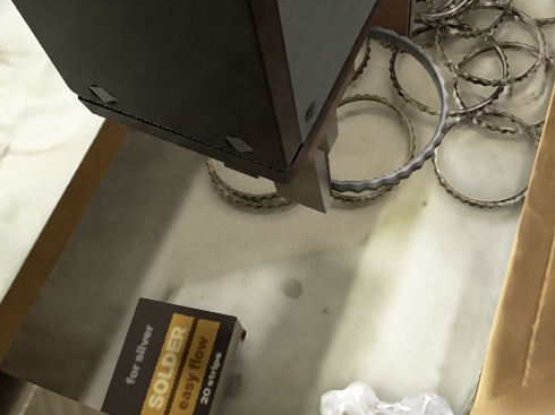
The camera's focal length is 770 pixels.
Estimate the real-world distance between the small solder box seen at (184,363) and the dark grey bangle seen at (420,58). [cm] Format: JSON
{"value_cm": 21.3}
The dark grey bangle seen at (420,58) — depth? [cm] Format: JSON
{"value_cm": 25.0}
How far away from the viewer does point (515,1) sit? [cm] Format: JSON
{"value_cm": 48.5}
How far back from the lens is the small solder box seen at (184,363)? [cm] Format: JSON
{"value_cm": 39.2}
Tell me the distance between the camera and point (195,128). [cm] Format: JSON
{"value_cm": 13.0}
How much further away from here is point (269,171) than point (102,29)? [cm] Format: JSON
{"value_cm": 2.0}
